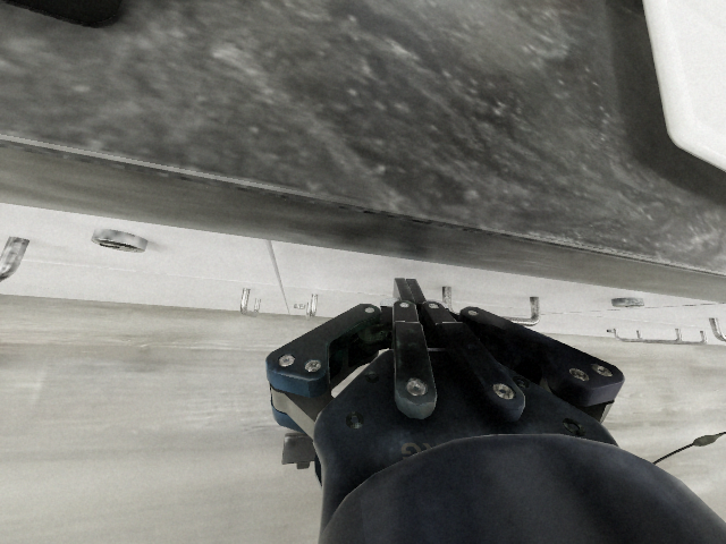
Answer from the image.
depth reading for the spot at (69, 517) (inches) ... 24.6
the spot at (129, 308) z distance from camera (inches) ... 29.7
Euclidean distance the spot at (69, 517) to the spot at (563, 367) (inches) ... 45.2
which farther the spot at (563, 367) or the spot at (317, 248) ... spot at (317, 248)
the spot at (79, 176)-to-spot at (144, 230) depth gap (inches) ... 2.4
